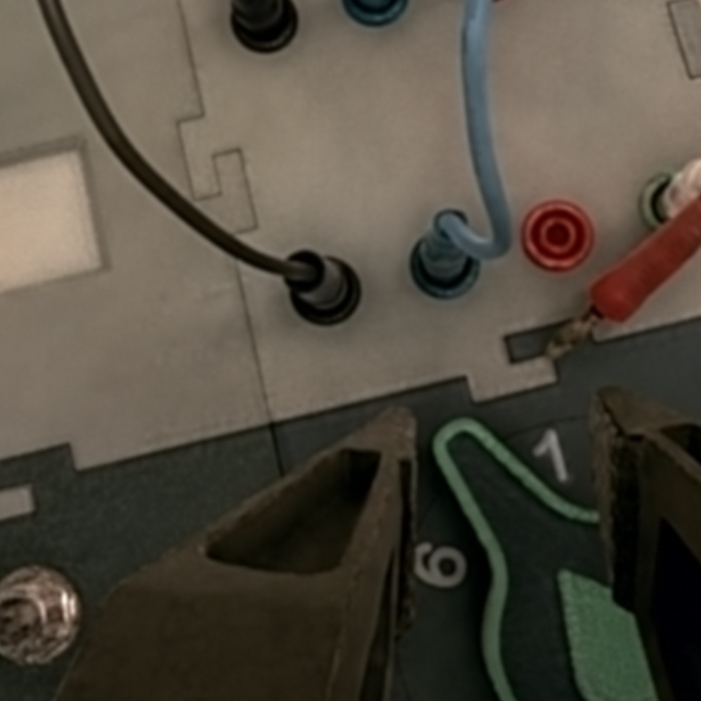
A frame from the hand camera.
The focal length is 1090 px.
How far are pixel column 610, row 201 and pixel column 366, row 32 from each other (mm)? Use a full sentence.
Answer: The segment joining pixel column 610, row 201 and pixel column 366, row 32 has a length of 59 millimetres.
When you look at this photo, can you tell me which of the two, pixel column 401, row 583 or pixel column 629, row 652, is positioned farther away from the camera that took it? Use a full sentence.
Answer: Of pixel column 401, row 583 and pixel column 629, row 652, the camera is farther from pixel column 629, row 652.
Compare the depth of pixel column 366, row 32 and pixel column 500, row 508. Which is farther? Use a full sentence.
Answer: From the camera's viewpoint, the farther of pixel column 366, row 32 and pixel column 500, row 508 is pixel column 366, row 32.
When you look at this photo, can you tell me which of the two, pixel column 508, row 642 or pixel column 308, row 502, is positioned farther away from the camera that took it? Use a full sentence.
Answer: Of pixel column 508, row 642 and pixel column 308, row 502, the more distant from the viewpoint is pixel column 508, row 642.
